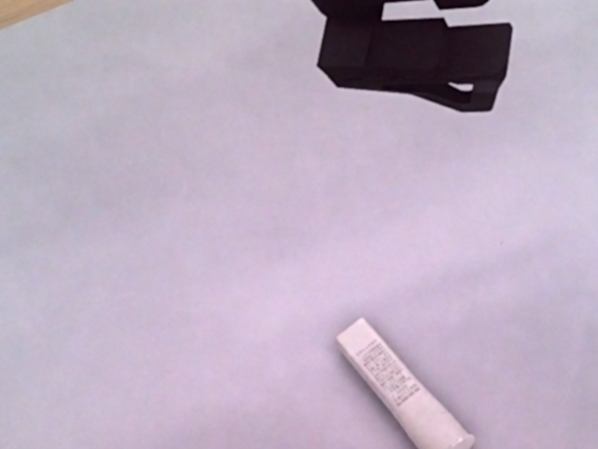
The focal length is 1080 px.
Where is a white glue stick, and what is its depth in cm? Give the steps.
Location: (385, 381)
Edges: (348, 327), (418, 411)
Size in pixels = √((418 - 348)² + (411 - 327)²) = 109 px
Physical size ≈ 6.0 cm
Depth = focal length · physical size / size in pixels = 1080 · 6.0 / 109 = 59.4 cm
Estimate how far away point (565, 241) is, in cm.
59.6
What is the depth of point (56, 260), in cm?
64.3
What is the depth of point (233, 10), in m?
0.695
